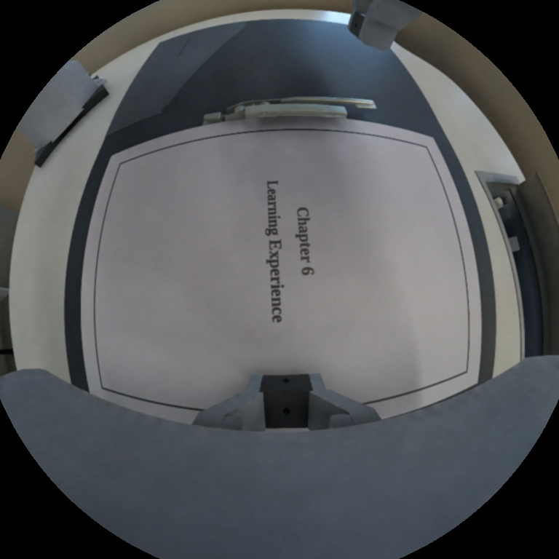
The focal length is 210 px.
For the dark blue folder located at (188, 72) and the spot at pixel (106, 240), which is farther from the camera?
the dark blue folder located at (188, 72)

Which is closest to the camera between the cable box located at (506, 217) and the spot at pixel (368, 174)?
the spot at pixel (368, 174)

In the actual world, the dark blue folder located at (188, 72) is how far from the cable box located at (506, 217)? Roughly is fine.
roughly 46 cm

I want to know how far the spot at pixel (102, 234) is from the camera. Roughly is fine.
roughly 11 cm

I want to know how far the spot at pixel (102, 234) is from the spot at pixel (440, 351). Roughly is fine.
roughly 25 cm

